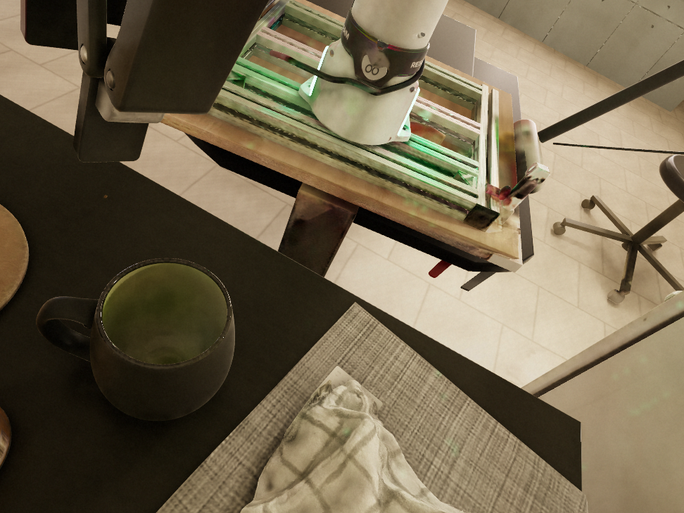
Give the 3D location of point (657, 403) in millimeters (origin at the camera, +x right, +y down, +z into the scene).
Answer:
(416, 194, 572)

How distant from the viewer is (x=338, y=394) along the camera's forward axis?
15.16 inches

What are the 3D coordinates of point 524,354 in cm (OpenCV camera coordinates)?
(65.0, 34.8, 153.9)

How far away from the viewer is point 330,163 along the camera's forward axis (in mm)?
650

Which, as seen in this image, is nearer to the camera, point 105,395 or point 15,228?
point 105,395

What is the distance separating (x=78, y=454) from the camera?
31.8cm

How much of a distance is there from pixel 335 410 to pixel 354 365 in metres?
0.085

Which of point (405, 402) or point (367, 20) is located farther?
point (367, 20)

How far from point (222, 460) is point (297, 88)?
21.65 inches

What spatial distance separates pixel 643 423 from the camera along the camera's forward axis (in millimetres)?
575

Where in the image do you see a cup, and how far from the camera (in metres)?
(134,322), 0.364 metres

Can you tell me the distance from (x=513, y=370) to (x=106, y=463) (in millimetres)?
1404

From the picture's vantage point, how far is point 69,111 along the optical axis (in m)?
1.546

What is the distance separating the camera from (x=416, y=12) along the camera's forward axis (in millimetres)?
512

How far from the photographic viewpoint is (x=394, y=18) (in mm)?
518

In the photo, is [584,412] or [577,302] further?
[577,302]

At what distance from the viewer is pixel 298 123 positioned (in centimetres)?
62.5

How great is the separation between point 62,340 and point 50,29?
236 mm
